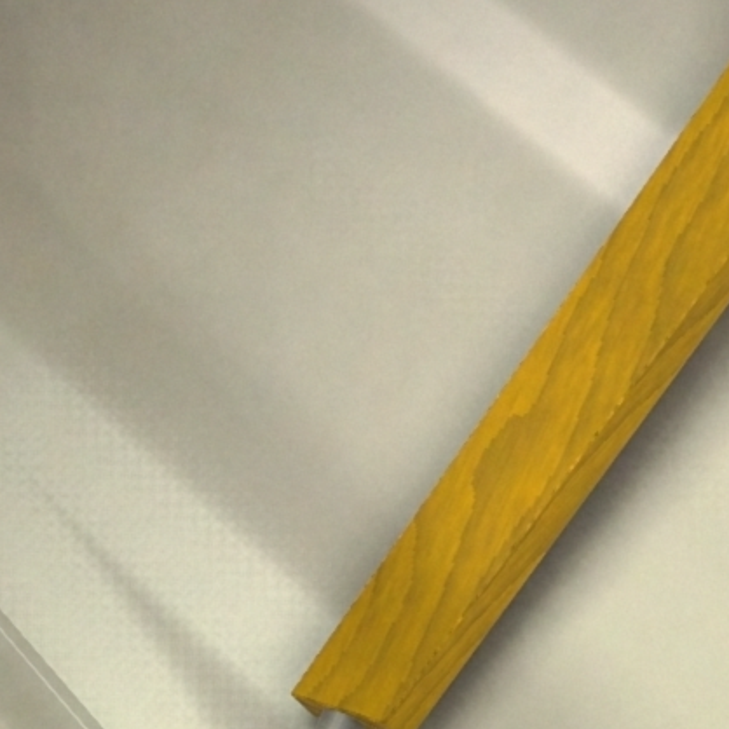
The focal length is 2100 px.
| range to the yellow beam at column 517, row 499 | 28 cm |
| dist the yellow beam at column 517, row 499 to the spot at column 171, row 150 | 8 cm |
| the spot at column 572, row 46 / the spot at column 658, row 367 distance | 6 cm |
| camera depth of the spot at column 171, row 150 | 32 cm |
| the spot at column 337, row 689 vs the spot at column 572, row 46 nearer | the spot at column 337, row 689 |
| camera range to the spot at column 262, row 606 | 29 cm |
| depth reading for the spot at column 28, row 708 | 28 cm |
